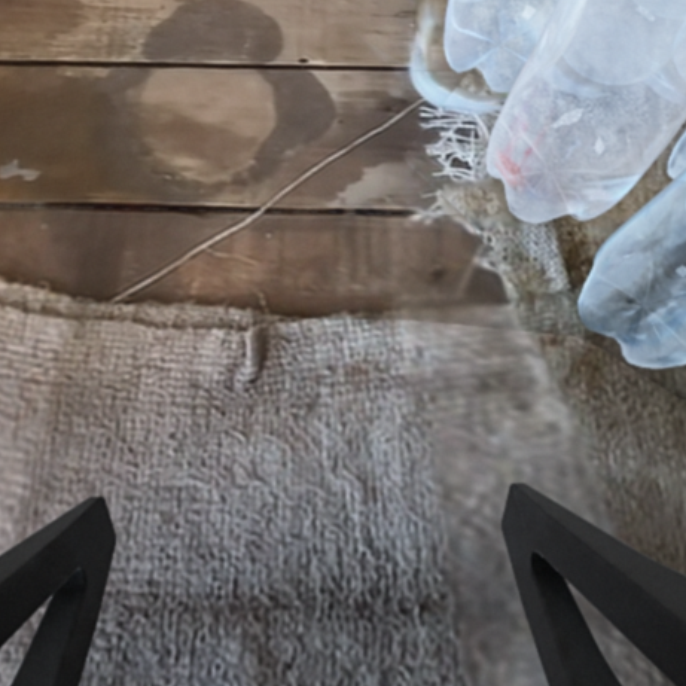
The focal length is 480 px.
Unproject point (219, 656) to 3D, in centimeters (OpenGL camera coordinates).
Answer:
(-4.9, -12.4, -18.1)

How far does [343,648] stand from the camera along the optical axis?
0.184m

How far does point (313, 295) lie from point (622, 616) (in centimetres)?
18.8

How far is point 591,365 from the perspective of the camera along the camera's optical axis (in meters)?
0.228

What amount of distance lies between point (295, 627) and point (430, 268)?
17.3 cm

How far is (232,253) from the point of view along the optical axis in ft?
0.805

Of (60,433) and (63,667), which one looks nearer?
(63,667)

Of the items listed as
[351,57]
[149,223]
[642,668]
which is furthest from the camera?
[351,57]

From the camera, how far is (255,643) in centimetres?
18.3

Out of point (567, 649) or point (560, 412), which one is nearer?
point (567, 649)

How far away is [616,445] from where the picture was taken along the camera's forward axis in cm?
21.5

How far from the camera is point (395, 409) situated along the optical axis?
0.217 metres

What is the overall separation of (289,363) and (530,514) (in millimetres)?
142

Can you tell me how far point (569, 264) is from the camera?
248 millimetres

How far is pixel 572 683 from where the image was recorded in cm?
8.5

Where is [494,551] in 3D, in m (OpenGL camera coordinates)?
(0.063, -0.087, -0.199)

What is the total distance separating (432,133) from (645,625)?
10.08 inches

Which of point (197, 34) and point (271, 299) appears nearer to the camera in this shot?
point (271, 299)

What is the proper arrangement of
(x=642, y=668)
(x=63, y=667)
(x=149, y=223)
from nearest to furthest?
(x=63, y=667) → (x=642, y=668) → (x=149, y=223)

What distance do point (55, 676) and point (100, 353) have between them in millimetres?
162

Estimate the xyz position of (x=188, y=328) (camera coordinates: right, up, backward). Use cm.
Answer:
(-7.3, 0.7, -22.7)

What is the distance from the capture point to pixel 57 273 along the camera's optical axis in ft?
0.783

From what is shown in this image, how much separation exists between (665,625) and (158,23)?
1.175 feet
